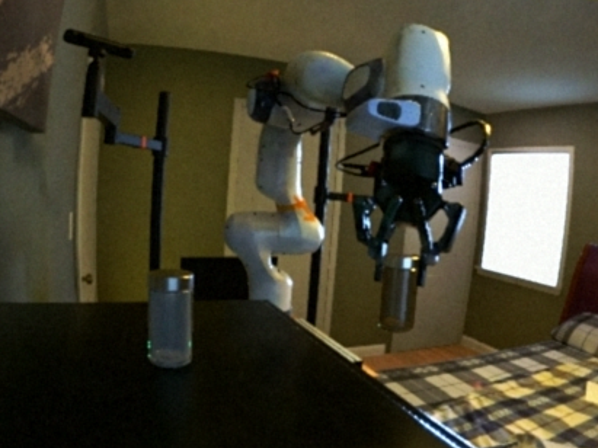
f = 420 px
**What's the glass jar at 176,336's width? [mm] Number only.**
42

